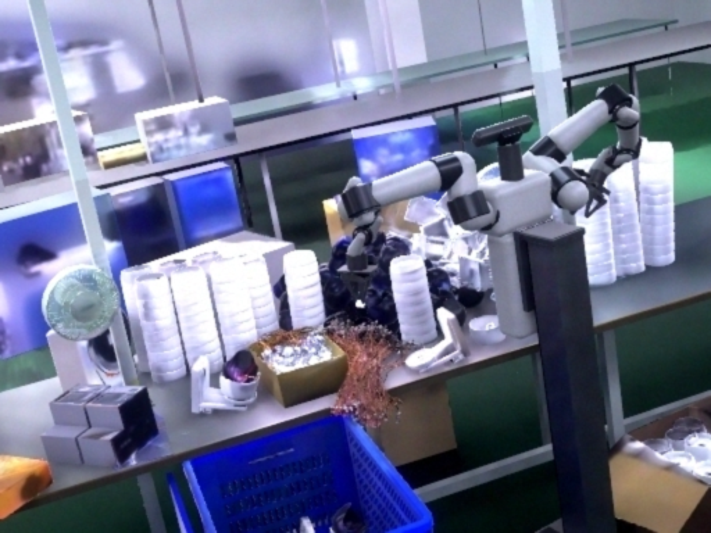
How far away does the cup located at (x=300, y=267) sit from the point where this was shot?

10.3 feet.

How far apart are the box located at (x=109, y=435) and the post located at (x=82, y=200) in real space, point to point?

2.1 feet.

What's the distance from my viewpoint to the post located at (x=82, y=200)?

9.2 feet.

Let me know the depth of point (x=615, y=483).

9.8 feet.

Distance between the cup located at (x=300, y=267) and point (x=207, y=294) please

1.0 feet.

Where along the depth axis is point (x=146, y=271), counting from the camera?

10.5 feet.

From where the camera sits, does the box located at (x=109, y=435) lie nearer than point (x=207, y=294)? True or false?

True.

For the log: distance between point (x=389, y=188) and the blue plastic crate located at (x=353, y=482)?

3.0 feet.

